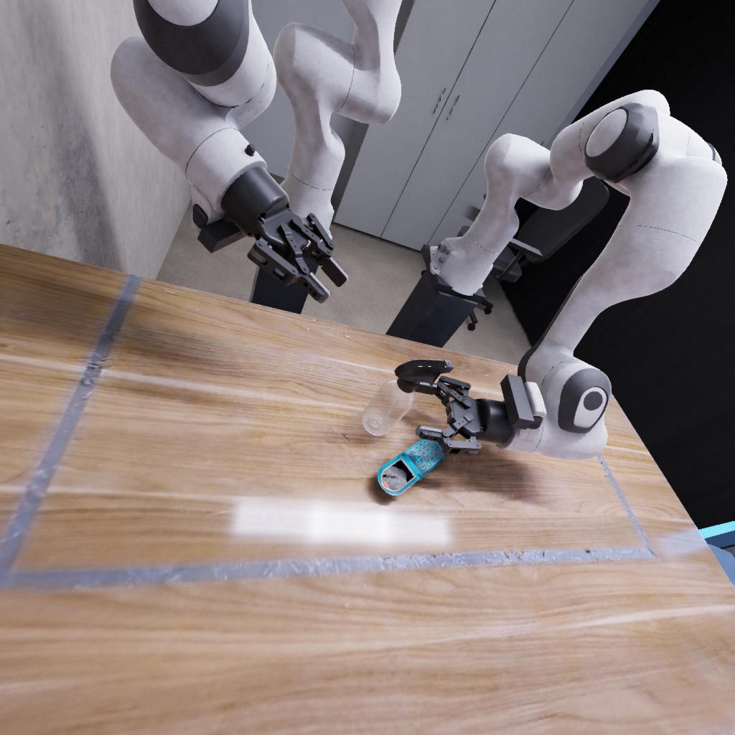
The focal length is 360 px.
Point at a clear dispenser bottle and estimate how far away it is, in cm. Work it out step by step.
Pixel: (391, 407)
Endpoints: (373, 398), (400, 419)
Size in the image = √((400 - 373)² + (419 - 398)²) = 34 px
Actual size ≈ 5.7 cm
Depth = focal length × actual size / size in the image = 360 × 5.7 / 34 = 60.4 cm
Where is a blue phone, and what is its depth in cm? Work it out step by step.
Pixel: (418, 466)
Endpoints: (400, 453), (420, 480)
Size in the image = √((420 - 400)² + (480 - 453)²) = 34 px
Actual size ≈ 5.7 cm
Depth = focal length × actual size / size in the image = 360 × 5.7 / 34 = 60.4 cm
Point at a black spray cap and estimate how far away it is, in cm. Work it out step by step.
Pixel: (408, 370)
Endpoints: (396, 380), (452, 365)
Size in the image = √((452 - 396)² + (380 - 365)²) = 58 px
Actual size ≈ 8.9 cm
Depth = focal length × actual size / size in the image = 360 × 8.9 / 58 = 55.2 cm
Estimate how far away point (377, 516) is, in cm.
55.1
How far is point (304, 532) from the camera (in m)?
0.495
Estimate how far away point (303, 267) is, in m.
0.454
